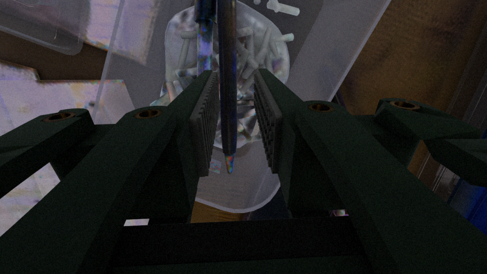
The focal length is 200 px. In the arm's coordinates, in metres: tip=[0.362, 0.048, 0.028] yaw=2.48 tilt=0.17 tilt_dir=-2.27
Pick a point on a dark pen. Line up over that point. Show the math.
Dark pen: at (226, 125)
Where the gripper would land: (236, 87)
Offset right in the image ~ -0.007 m
Offset up in the image ~ -0.025 m
Image right, in the arm's axes = (cos(yaw), sin(yaw)) = (cos(2.48), sin(2.48)) = (-0.789, 0.614)
Image up, in the arm's axes = (-sin(yaw), cos(yaw)) = (-0.614, -0.789)
Move = offset right * image right + offset up * image up = -0.007 * (-0.789, 0.614) + (-0.025) * (-0.614, -0.789) = (0.021, 0.015) m
Goal = tip + move = (0.362, 0.048) + (0.021, 0.015) = (0.383, 0.063) m
Distance to move = sqrt(0.021**2 + 0.015**2) = 0.026 m
Already lined up (within 0.02 m)? 0.026 >= 0.02, so no
